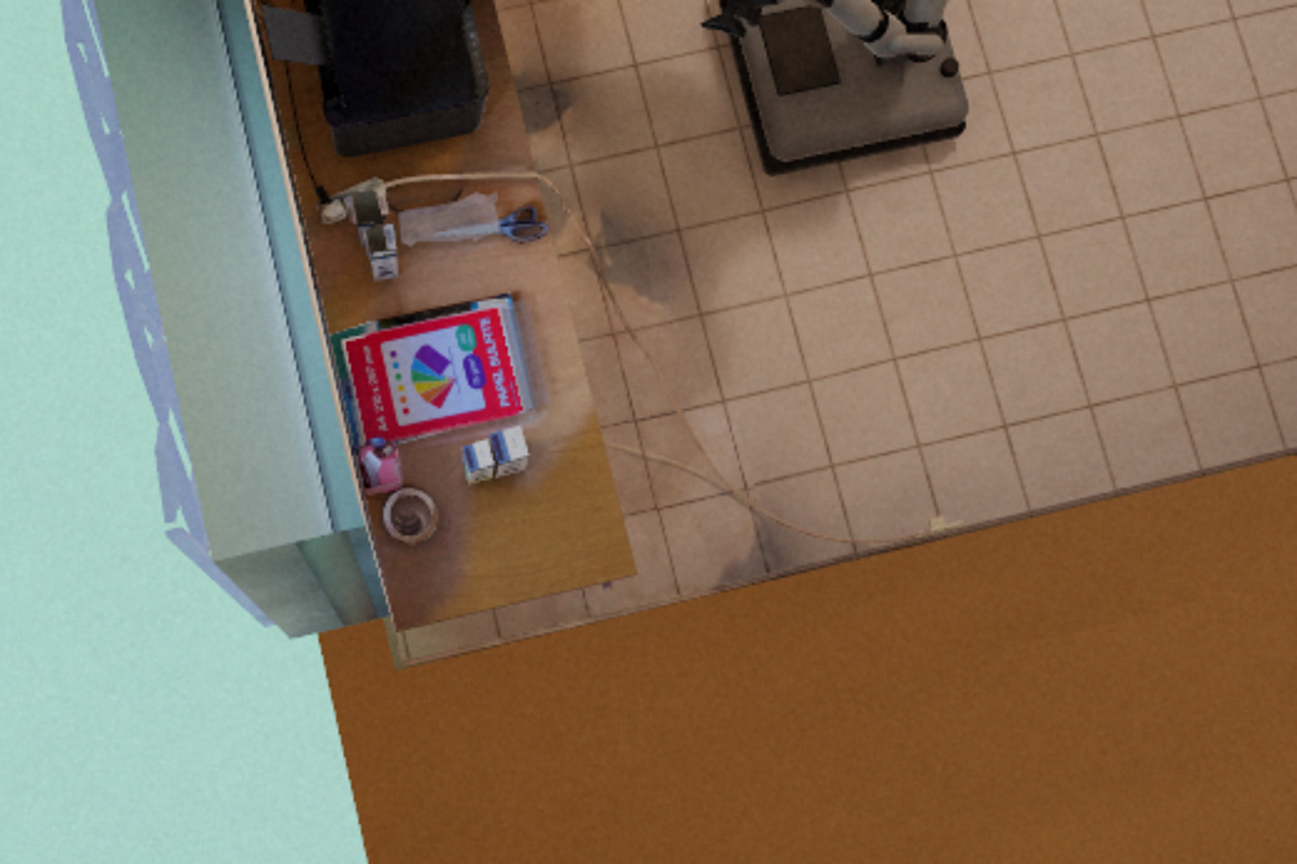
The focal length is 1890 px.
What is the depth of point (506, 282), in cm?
356.8
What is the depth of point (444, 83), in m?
3.456
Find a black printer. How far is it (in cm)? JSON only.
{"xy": [394, 73], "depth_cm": 345.7}
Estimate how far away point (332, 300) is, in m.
3.550
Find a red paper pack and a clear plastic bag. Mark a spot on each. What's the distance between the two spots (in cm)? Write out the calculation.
Red paper pack: at (421, 382), depth ≈ 350.8 cm
Clear plastic bag: at (476, 210), depth ≈ 357.0 cm
Difference in the image plane ≈ 33.9 cm
Depth difference = 357.0 − 350.8 = 6.2 cm
Distance = √(difference in the image plane² + depth difference²) = √(33.9² + 6.2²) = 34.5 cm
